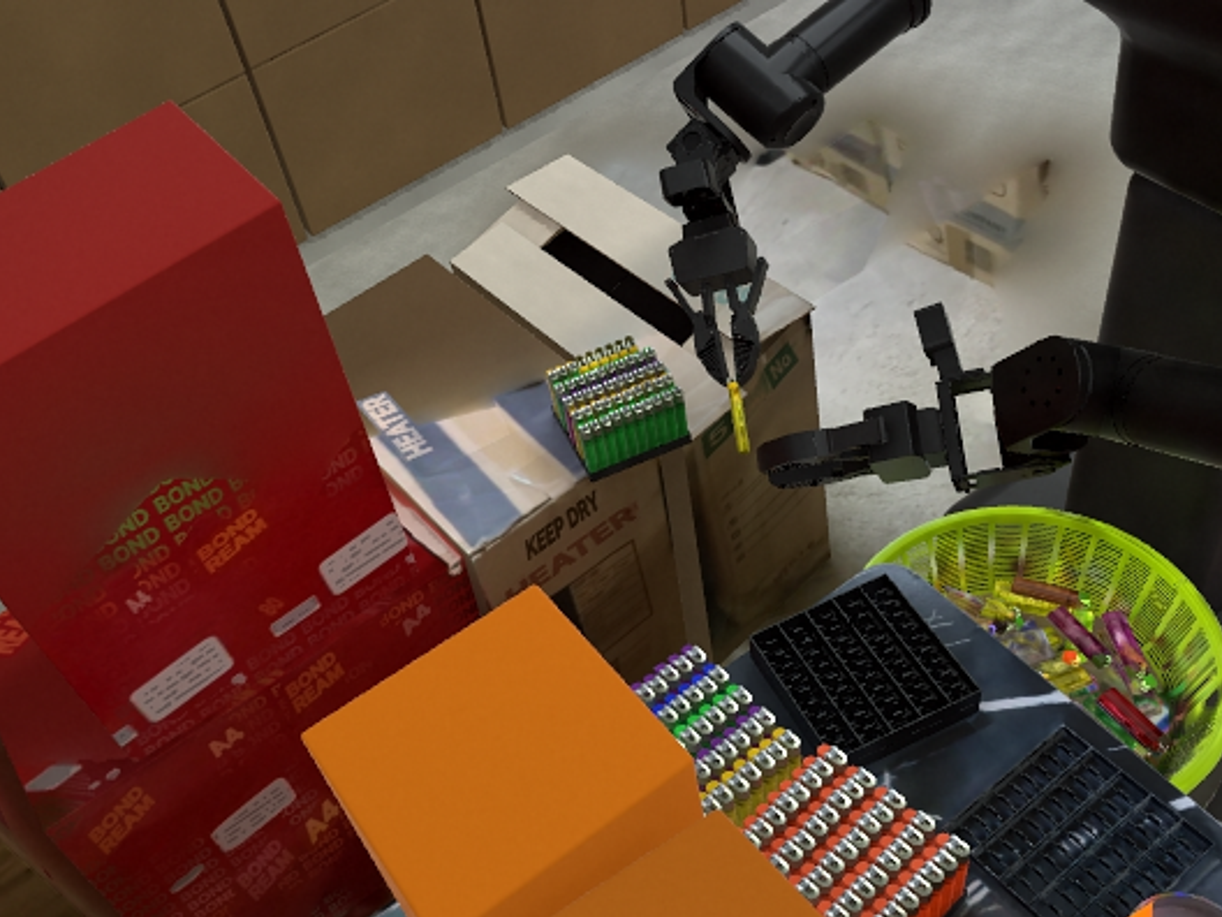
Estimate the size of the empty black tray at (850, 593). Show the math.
Actual size ~ 12.6 cm
Edges: (789, 704), (936, 634)
Size in the image = sqrt((936 - 789)**2 + (704 - 634)**2) = 163 px
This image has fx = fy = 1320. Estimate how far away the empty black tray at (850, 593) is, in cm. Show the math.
Depth = focal length * actual size / size in the image = 1320 * 12.6 / 163 = 102.0 cm
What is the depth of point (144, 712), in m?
1.323
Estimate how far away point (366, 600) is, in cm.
142.9
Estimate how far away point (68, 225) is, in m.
1.115
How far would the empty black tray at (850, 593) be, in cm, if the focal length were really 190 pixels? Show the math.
Depth = focal length * actual size / size in the image = 190 * 12.6 / 163 = 14.7 cm
